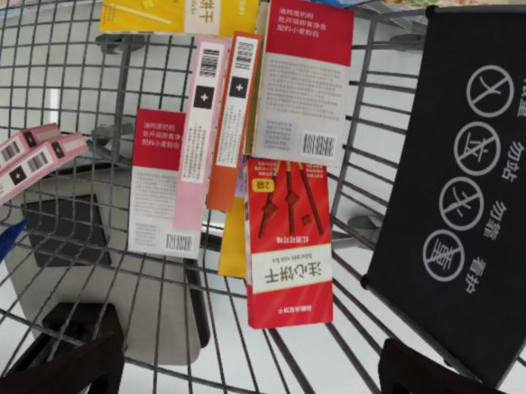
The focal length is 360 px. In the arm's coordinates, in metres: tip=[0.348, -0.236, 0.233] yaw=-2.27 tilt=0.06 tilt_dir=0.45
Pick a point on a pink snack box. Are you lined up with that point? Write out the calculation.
Pink snack box: at (194, 198)
Where the gripper would land: (271, 188)
Error right in the picture ≈ -0.060 m
Error up in the picture ≈ 0.002 m
Picture right, in the arm's axes = (cos(yaw), sin(yaw)) = (cos(-2.27), sin(-2.27)) = (-0.644, -0.765)
Picture up, in the arm's axes = (-sin(yaw), cos(yaw)) = (0.765, -0.644)
Move = error right × picture right + error up × picture up = -0.060 × (-0.644, -0.765) + 0.002 × (0.765, -0.644) = (0.040, 0.045) m
Goal = tip + move = (0.348, -0.236) + (0.040, 0.045) = (0.388, -0.191) m
Length of the move = √(0.040² + 0.045²) = 0.060 m
Lined up (within 0.02 m)? 0.060 ≥ 0.02, so no
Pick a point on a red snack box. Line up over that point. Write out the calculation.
Red snack box: at (295, 226)
Where the gripper would land: (271, 188)
Error right in the picture ≈ 0.023 m
Error up in the picture ≈ -0.034 m
Picture right, in the arm's axes = (cos(yaw), sin(yaw)) = (cos(-2.27), sin(-2.27)) = (-0.644, -0.765)
Picture up, in the arm's axes = (-sin(yaw), cos(yaw)) = (0.765, -0.644)
Move = error right × picture right + error up × picture up = 0.023 × (-0.644, -0.765) + (-0.034) × (0.765, -0.644) = (-0.041, 0.004) m
Goal = tip + move = (0.348, -0.236) + (-0.041, 0.004) = (0.307, -0.232) m
Length of the move = √((-0.041)² + 0.004²) = 0.041 m
Already lined up (within 0.02 m)? 0.041 ≥ 0.02, so no
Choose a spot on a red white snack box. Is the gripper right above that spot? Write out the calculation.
Red white snack box: at (305, 114)
Where the gripper would land: (271, 188)
Error right in the picture ≈ 0.029 m
Error up in the picture ≈ 0.069 m
Picture right, in the arm's axes = (cos(yaw), sin(yaw)) = (cos(-2.27), sin(-2.27)) = (-0.644, -0.765)
Picture up, in the arm's axes = (-sin(yaw), cos(yaw)) = (0.765, -0.644)
Move = error right × picture right + error up × picture up = 0.029 × (-0.644, -0.765) + 0.069 × (0.765, -0.644) = (0.034, -0.067) m
Goal = tip + move = (0.348, -0.236) + (0.034, -0.067) = (0.382, -0.303) m
Length of the move = √(0.034² + (-0.067)²) = 0.075 m
Lined up (within 0.02 m)? 0.075 ≥ 0.02, so no
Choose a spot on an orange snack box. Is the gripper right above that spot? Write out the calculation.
Orange snack box: at (224, 190)
Where the gripper would land: (271, 188)
Error right in the picture ≈ -0.040 m
Error up in the picture ≈ 0.002 m
Picture right, in the arm's axes = (cos(yaw), sin(yaw)) = (cos(-2.27), sin(-2.27)) = (-0.644, -0.765)
Picture up, in the arm's axes = (-sin(yaw), cos(yaw)) = (0.765, -0.644)
Move = error right × picture right + error up × picture up = -0.040 × (-0.644, -0.765) + 0.002 × (0.765, -0.644) = (0.027, 0.029) m
Goal = tip + move = (0.348, -0.236) + (0.027, 0.029) = (0.375, -0.207) m
Length of the move = √(0.027² + 0.029²) = 0.040 m
Lined up (within 0.02 m)? 0.040 ≥ 0.02, so no
